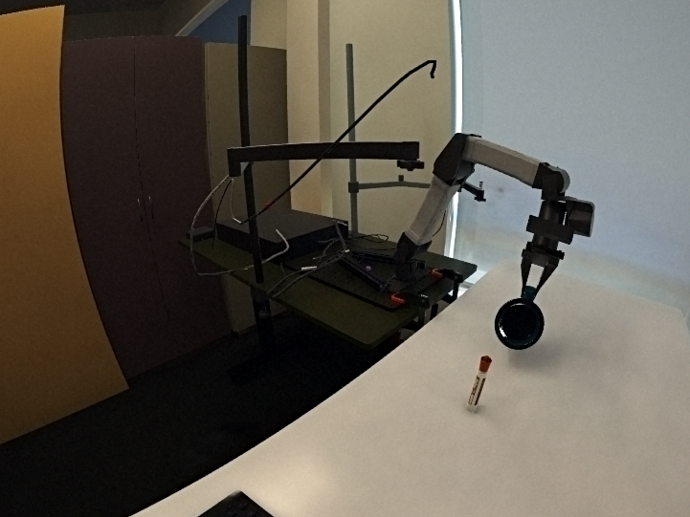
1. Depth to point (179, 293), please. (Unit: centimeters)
about 178.7 centimetres
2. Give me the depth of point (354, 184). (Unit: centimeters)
about 128.9 centimetres
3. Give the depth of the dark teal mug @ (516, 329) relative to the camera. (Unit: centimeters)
about 65.9 centimetres
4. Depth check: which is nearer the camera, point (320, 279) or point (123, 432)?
point (320, 279)
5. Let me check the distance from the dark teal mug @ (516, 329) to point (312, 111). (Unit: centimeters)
about 167.3 centimetres
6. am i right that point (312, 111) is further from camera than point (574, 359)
yes
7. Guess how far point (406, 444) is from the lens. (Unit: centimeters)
about 46.0 centimetres
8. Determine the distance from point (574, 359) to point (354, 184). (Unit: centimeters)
about 98.8 centimetres
